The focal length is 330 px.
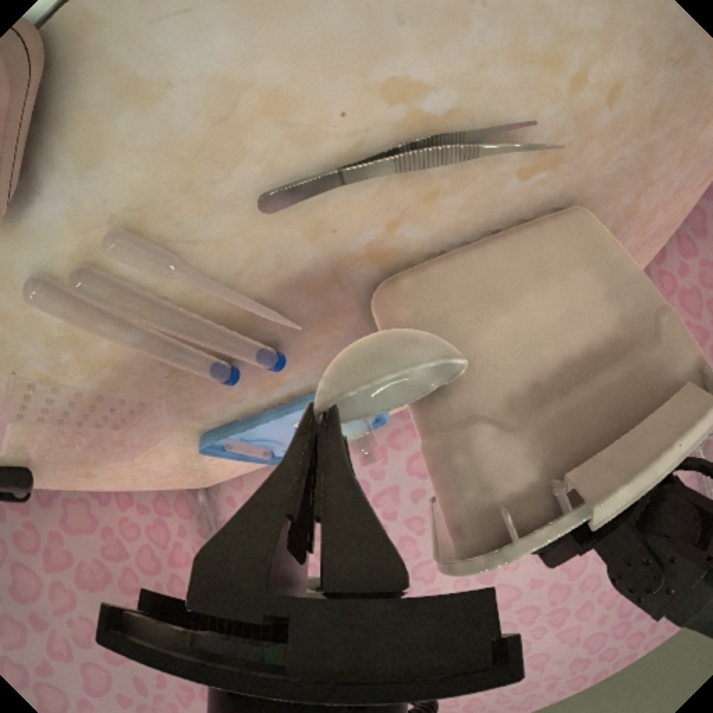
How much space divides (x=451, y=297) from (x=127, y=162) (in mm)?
170

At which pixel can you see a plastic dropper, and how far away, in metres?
(141, 254), 0.102 metres

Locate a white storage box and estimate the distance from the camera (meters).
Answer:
[552,431], 0.140 meters

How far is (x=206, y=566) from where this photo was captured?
6.0cm

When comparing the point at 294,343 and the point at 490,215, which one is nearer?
the point at 490,215

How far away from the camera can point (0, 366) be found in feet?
0.374

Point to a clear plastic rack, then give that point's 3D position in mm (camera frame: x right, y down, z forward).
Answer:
(50,415), at (-234, 45, 172)

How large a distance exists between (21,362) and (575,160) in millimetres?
361

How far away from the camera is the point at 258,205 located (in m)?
0.118

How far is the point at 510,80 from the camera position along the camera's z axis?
9.3cm

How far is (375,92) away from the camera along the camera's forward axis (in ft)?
0.297

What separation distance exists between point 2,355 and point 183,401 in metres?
0.161

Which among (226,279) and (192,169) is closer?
(192,169)

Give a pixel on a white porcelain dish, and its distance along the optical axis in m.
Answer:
(429, 362), 0.101 m

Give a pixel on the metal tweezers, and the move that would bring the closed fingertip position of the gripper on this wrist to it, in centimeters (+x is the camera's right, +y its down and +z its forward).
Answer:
[408,158], offset (3.4, -10.1, -2.0)

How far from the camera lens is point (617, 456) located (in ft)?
0.357

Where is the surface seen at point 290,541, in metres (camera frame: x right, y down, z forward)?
(-0.025, 0.069, 0.108)

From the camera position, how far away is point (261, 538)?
0.226ft

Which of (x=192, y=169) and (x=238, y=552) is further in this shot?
(x=192, y=169)

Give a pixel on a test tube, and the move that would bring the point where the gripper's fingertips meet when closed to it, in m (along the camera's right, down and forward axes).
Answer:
[89, 277], offset (-0.093, -0.054, -0.033)

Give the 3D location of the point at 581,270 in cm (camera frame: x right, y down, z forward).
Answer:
(14.0, -5.3, 16.8)

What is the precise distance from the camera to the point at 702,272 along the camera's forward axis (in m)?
0.357

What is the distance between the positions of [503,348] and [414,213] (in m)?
0.086
